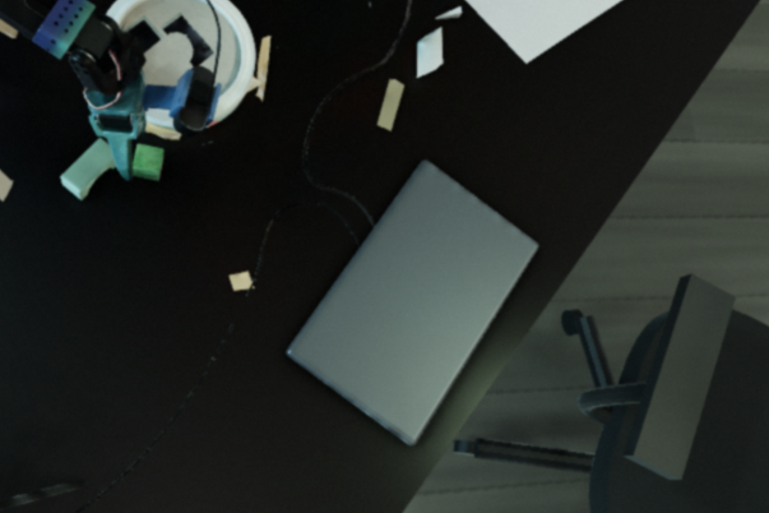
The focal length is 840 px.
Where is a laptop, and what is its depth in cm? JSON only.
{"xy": [424, 259], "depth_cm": 97.0}
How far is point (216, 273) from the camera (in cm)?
92.9
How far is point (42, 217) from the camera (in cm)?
90.3
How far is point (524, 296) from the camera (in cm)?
100.5
